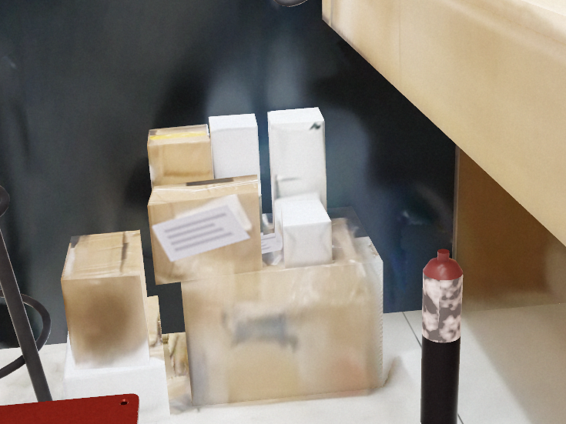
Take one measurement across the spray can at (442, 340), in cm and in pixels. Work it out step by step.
True size ≈ 6.0 cm
Endpoints: (422, 340), (460, 340)
Size in pixels = 460 - 422 = 38 px
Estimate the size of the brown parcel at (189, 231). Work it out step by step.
True size ≈ 18.2 cm
Endpoints: (150, 236), (260, 223)
Size in pixels = √((260 - 150)² + (236 - 223)²) = 111 px
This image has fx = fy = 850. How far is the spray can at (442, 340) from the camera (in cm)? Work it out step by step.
Distance = focal length · true size / size in pixels = 850 · 6.0 / 38 = 134.2 cm
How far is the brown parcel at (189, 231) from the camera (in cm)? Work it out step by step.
Distance = focal length · true size / size in pixels = 850 · 18.2 / 111 = 139.4 cm
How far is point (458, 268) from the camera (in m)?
1.32
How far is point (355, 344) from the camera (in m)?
1.50
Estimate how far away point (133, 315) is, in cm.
142.1
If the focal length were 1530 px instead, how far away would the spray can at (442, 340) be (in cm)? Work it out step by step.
Distance = focal length · true size / size in pixels = 1530 · 6.0 / 38 = 241.6 cm
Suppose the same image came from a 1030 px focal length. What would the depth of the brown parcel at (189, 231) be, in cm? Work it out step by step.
Distance = focal length · true size / size in pixels = 1030 · 18.2 / 111 = 168.9 cm
